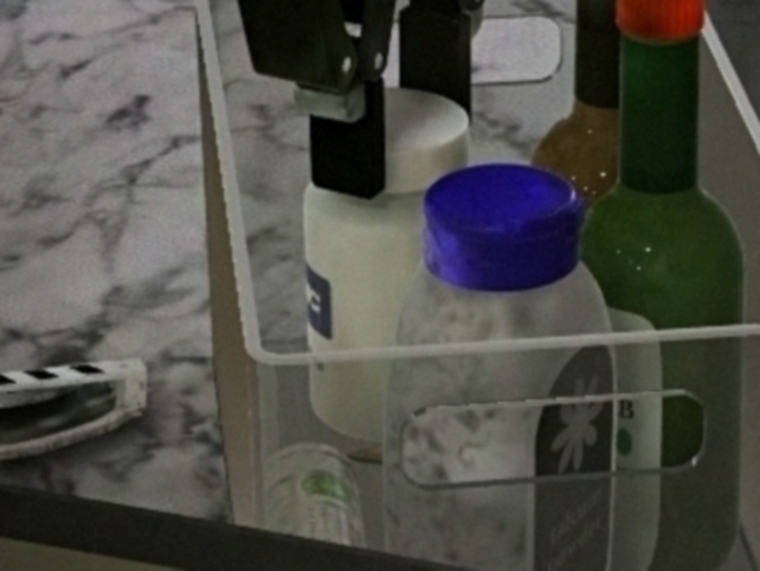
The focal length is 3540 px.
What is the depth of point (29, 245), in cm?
120.7
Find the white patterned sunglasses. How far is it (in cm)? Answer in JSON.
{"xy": [90, 396], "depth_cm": 109.6}
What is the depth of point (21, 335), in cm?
114.8
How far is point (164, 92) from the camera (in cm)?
132.4
